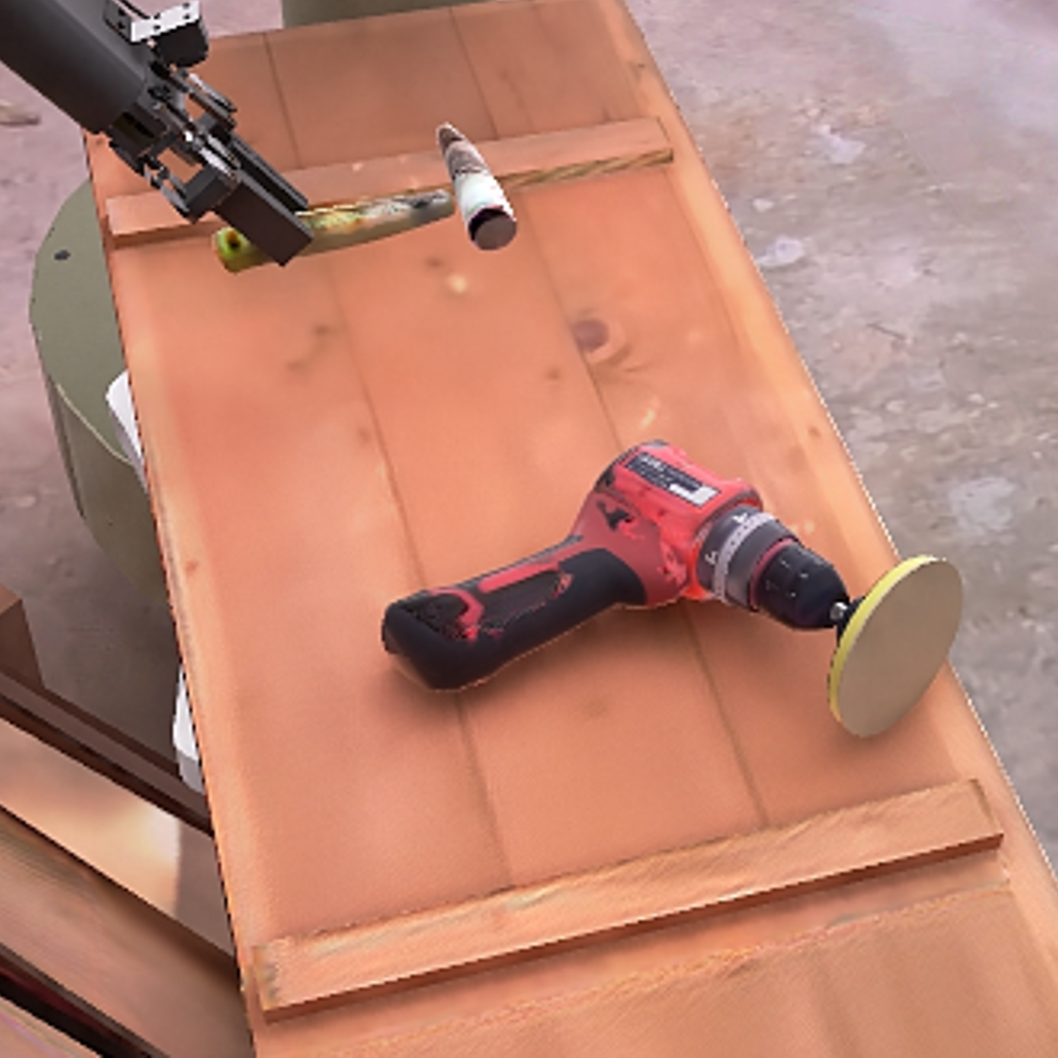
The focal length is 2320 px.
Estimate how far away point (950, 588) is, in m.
1.138
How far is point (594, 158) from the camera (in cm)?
145.2
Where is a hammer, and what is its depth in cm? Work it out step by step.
Location: (370, 226)
Endpoints: (311, 233), (454, 204)
Apparent size = sqrt((454 - 311)^2 + (233 - 204)^2) = 146 px
Physical size ≈ 7.7 cm
Distance from the camera = focal length * physical size / apparent size = 2320 * 7.7 / 146 = 122.4 cm
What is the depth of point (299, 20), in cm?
165.0
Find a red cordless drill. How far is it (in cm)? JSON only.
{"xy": [476, 626], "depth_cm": 112.5}
